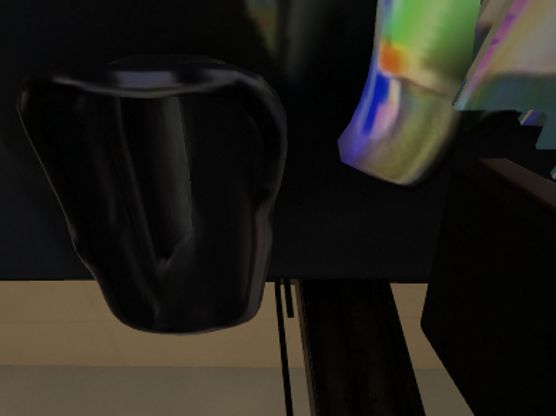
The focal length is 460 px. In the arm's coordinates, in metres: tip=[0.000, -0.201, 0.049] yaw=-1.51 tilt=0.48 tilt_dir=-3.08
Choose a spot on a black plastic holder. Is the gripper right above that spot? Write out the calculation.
Black plastic holder: pixel (200, 141)
Where the gripper would land: (193, 89)
Error right in the image ≈ 0.000 m
Error up in the image ≈ -0.035 m
Image right, in the arm's axes = (cos(yaw), sin(yaw)) = (cos(-1.51), sin(-1.51)) = (0.061, -0.998)
Image up, in the arm's axes = (-sin(yaw), cos(yaw)) = (0.998, 0.061)
Move = error right × image right + error up × image up = 0.000 × (0.061, -0.998) + (-0.035) × (0.998, 0.061) = (-0.035, -0.002) m
New position = tip + move = (0.000, -0.201) + (-0.035, -0.002) = (-0.035, -0.203) m
Length of the move = √((-0.035)² + (-0.002)²) = 0.035 m
Lined up (within 0.02 m)? 0.035 ≥ 0.02, so no
